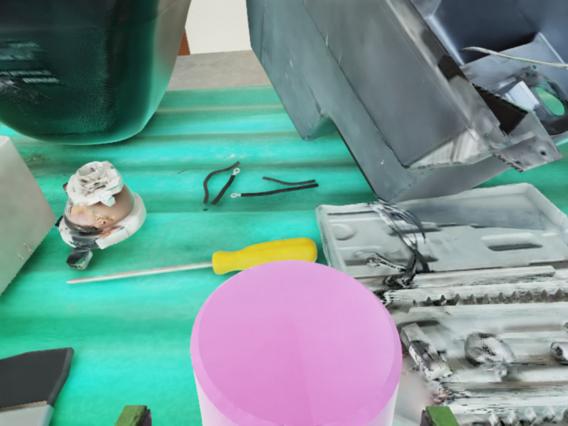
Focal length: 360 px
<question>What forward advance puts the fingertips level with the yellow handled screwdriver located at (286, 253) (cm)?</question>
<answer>Approximately 21.5cm.</answer>
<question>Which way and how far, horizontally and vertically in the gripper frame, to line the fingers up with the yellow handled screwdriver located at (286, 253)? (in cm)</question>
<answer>Right: 0.2cm, then down: 2.3cm.</answer>
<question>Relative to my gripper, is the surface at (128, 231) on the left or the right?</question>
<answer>Left.</answer>
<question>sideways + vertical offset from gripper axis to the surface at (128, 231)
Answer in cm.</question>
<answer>Left: 16.5cm, then down: 1.5cm.</answer>
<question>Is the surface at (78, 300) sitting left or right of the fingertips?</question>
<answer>Left.</answer>
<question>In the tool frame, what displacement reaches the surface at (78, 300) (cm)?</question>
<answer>Left: 19.8cm, then down: 6.8cm, then forward: 20.7cm.</answer>
